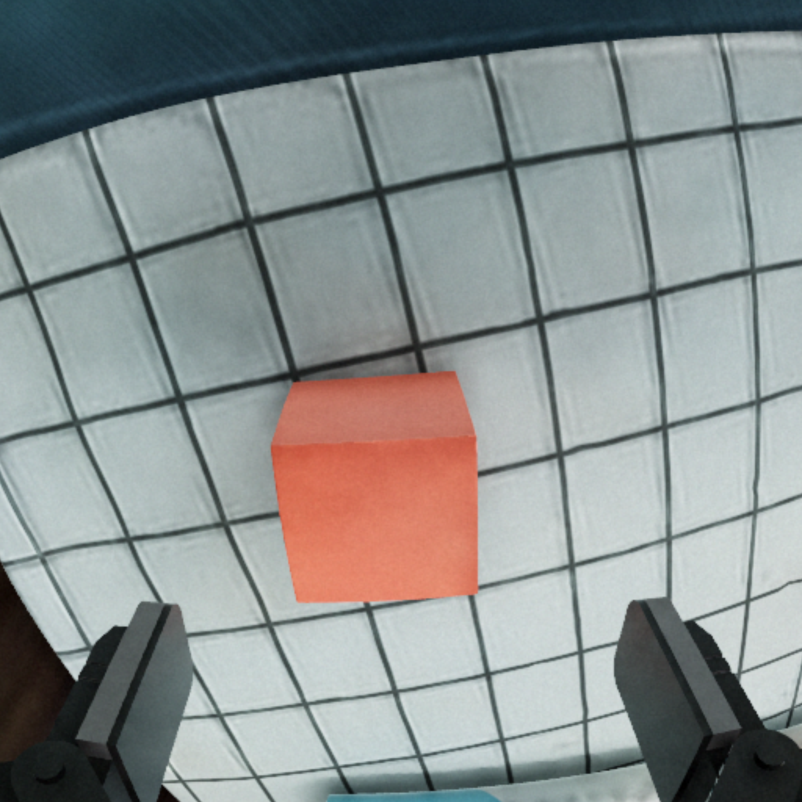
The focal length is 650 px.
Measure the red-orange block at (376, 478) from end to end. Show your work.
True size ≈ 6.5 cm
Endpoints: (369, 377), (385, 601)
Size in pixels = √((385 - 369)² + (601 - 377)²) = 225 px
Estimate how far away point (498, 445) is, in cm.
20.6
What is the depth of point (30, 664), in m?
0.231
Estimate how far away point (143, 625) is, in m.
0.103
